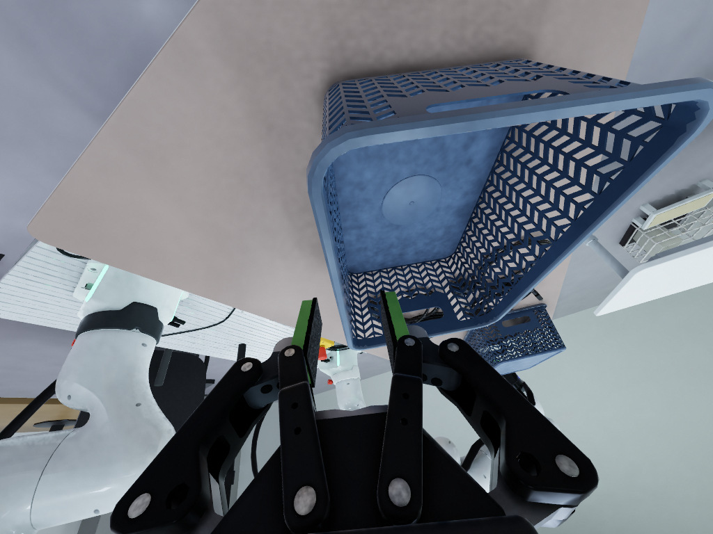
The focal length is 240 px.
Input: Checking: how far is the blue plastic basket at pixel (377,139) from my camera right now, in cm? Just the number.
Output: 10.6
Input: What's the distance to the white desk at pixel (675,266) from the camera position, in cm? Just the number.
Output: 101.6
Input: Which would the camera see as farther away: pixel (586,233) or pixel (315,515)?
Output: pixel (586,233)
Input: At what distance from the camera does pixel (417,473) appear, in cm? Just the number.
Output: 6.7
